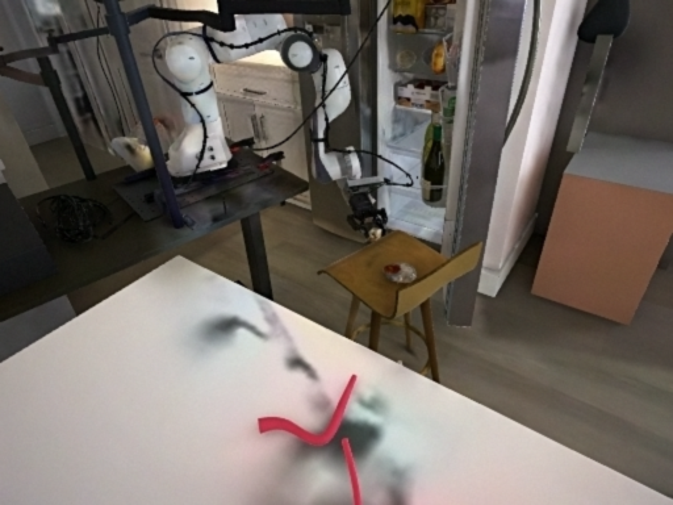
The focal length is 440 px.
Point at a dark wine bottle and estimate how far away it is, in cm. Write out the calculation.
Position in the image: (433, 159)
Edge pixels: (434, 125), (434, 185)
Size in the image = 185 − 125 = 60 px
True size ≈ 21.4 cm
Depth = focal length × true size / size in the image = 440 × 21.4 / 60 = 156.9 cm
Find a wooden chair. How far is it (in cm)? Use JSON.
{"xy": [367, 272], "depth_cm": 140.3}
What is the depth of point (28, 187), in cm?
205.3
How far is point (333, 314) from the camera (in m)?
2.10
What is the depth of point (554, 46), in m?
1.64
